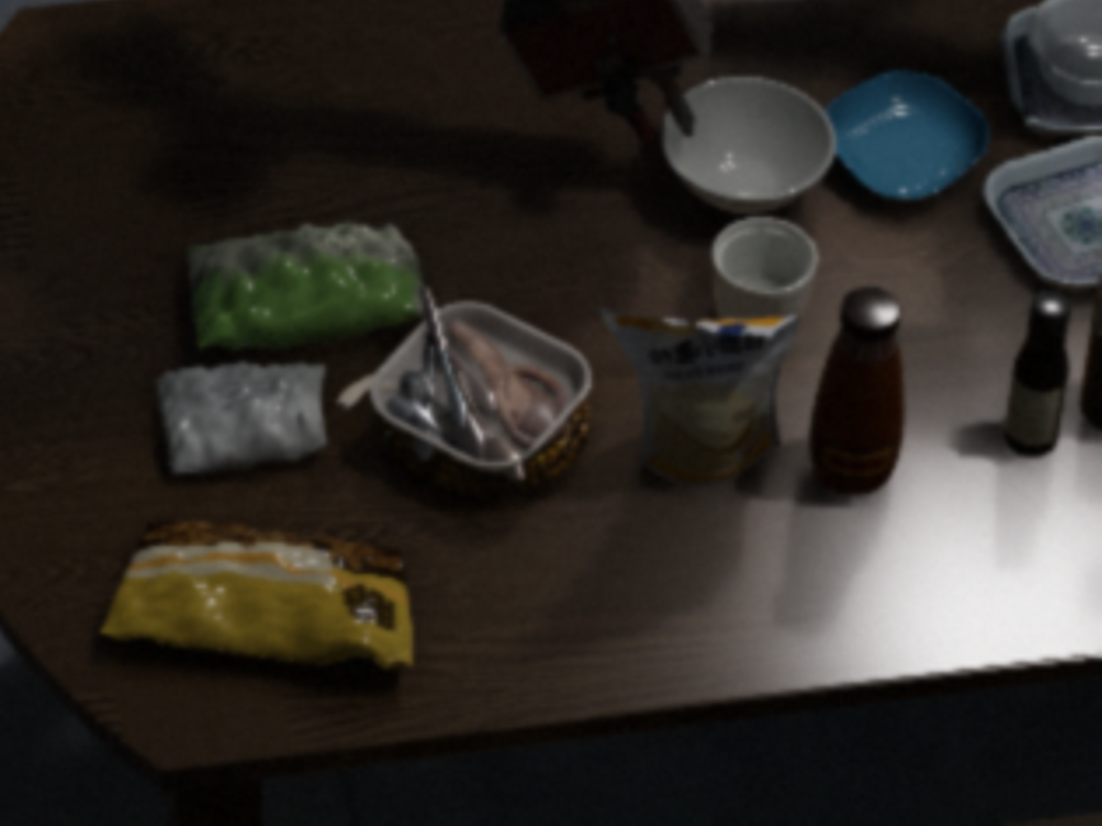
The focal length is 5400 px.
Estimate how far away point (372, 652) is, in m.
4.121
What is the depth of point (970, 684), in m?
4.168
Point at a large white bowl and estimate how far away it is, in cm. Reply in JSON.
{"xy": [757, 155], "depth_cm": 453.5}
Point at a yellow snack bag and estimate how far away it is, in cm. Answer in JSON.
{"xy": [215, 589], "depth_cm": 417.3}
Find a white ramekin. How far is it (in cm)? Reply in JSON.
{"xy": [753, 274], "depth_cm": 444.3}
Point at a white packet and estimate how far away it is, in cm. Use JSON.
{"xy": [243, 411], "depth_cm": 430.1}
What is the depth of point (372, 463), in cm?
431.2
